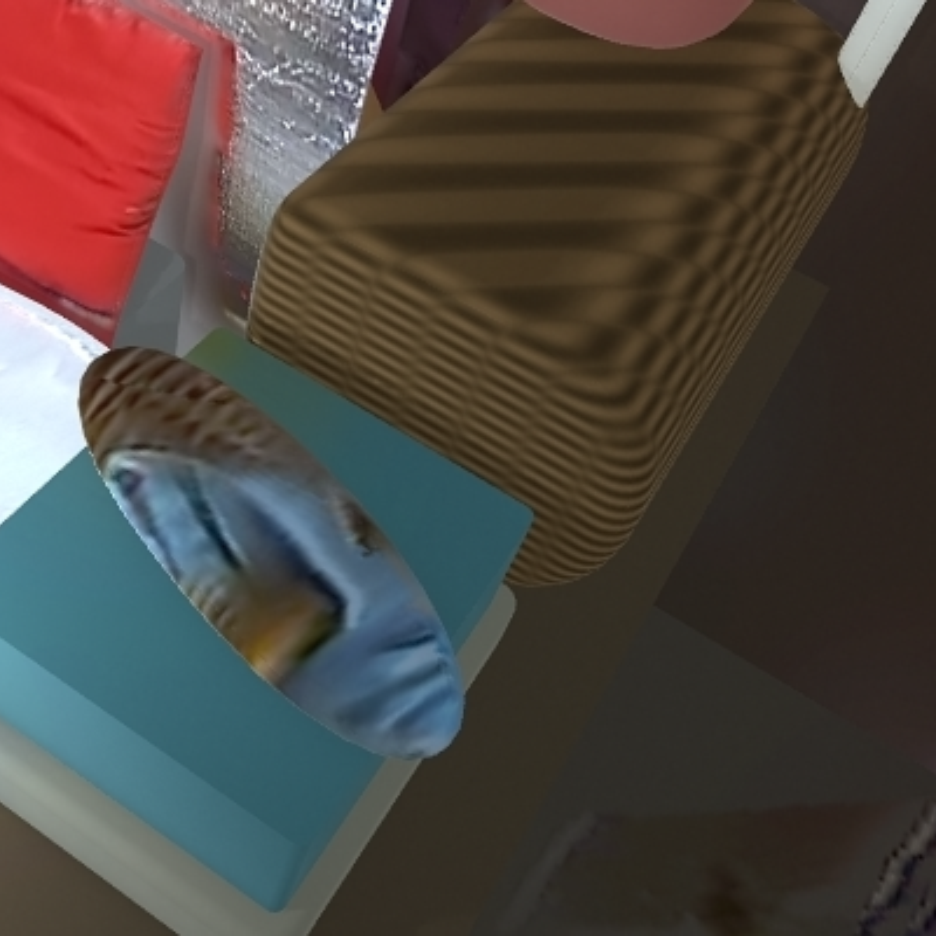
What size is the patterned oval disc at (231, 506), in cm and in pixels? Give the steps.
Real size ≈ 38.9 cm
Edge pixels: (93, 358), (451, 741)
Size in the image = √((451 − 93)² + (741 − 358)²) = 524 px
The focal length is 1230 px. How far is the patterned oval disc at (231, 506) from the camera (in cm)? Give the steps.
Depth = focal length × real size / size in the image = 1230 × 38.9 / 524 = 91.3 cm
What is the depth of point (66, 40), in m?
1.634
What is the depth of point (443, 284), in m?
0.929
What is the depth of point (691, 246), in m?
1.021
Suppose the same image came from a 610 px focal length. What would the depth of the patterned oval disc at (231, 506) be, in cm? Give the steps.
Depth = focal length × real size / size in the image = 610 × 38.9 / 524 = 45.3 cm
